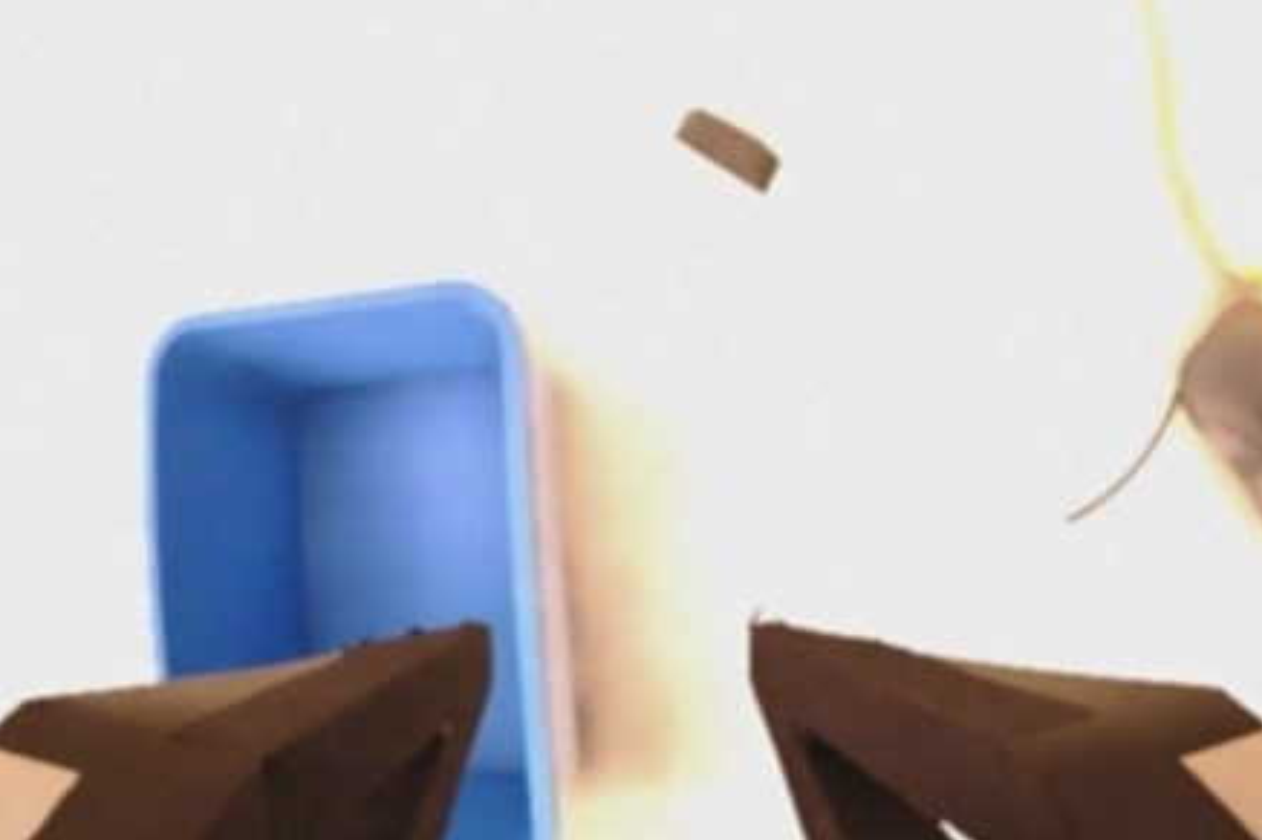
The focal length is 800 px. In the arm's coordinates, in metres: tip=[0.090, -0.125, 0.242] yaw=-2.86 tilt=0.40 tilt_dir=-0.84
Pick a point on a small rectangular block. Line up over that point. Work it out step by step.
Small rectangular block: at (714, 142)
Where the gripper would land: (687, 562)
Offset right in the picture ≈ 0.013 m
Offset up in the picture ≈ 0.145 m
Picture right, in the arm's axes = (cos(yaw), sin(yaw)) = (cos(-2.86), sin(-2.86)) = (-0.961, -0.278)
Picture up, in the arm's axes = (-sin(yaw), cos(yaw)) = (0.278, -0.961)
Move = offset right × picture right + offset up × picture up = 0.013 × (-0.961, -0.278) + 0.145 × (0.278, -0.961) = (0.028, -0.143) m
Goal = tip + move = (0.090, -0.125) + (0.028, -0.143) = (0.118, -0.268) m
Distance to move = √(0.028² + (-0.143)²) = 0.146 m
Already lined up (within 0.02 m)? 0.146 ≥ 0.02, so no
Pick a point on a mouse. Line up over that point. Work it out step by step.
Mouse: at (1234, 376)
Where the gripper would land: (687, 562)
Offset right in the picture ≈ 0.199 m
Offset up in the picture ≈ 0.053 m
Picture right, in the arm's axes = (cos(yaw), sin(yaw)) = (cos(-2.86), sin(-2.86)) = (-0.961, -0.278)
Picture up, in the arm's axes = (-sin(yaw), cos(yaw)) = (0.278, -0.961)
Move = offset right × picture right + offset up × picture up = 0.199 × (-0.961, -0.278) + 0.053 × (0.278, -0.961) = (-0.177, -0.106) m
Goal = tip + move = (0.090, -0.125) + (-0.177, -0.106) = (-0.087, -0.231) m
Distance to move = √((-0.177)² + (-0.106)²) = 0.206 m
Already lined up (within 0.02 m)? 0.206 ≥ 0.02, so no
